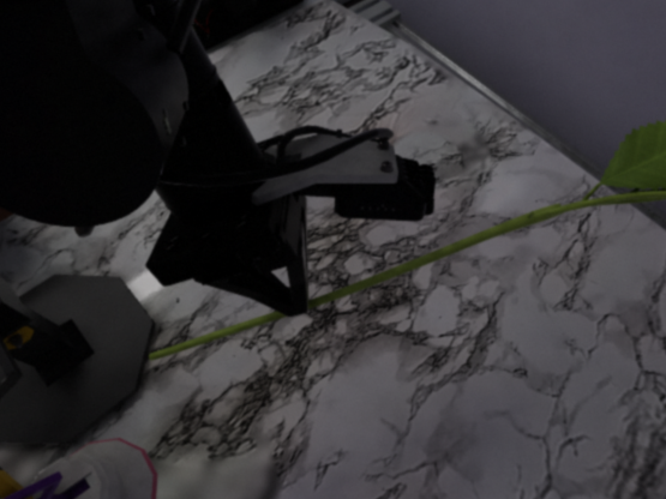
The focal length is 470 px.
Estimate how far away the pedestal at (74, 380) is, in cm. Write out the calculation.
Actual size ≈ 15.3 cm
Opposite edges: (70, 444), (82, 275)
Apparent size = √((82 - 70)² + (444 - 275)²) = 169 px
Depth = focal length × actual size / apparent size = 470 × 15.3 / 169 = 42.6 cm
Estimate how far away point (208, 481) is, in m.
0.390
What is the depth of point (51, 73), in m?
0.125
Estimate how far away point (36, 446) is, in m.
0.396
